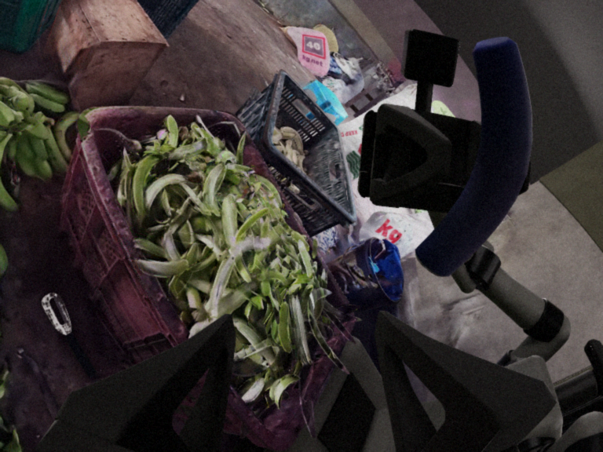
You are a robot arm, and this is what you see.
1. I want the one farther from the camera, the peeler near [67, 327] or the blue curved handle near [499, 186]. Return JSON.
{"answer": "peeler"}
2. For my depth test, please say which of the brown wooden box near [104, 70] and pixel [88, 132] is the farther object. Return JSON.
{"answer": "brown wooden box near [104, 70]"}
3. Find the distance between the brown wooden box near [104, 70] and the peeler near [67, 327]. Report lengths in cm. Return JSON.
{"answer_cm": 56.0}
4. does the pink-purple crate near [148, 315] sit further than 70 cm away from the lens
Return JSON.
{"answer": false}
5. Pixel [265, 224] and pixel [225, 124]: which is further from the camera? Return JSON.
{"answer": "pixel [225, 124]"}
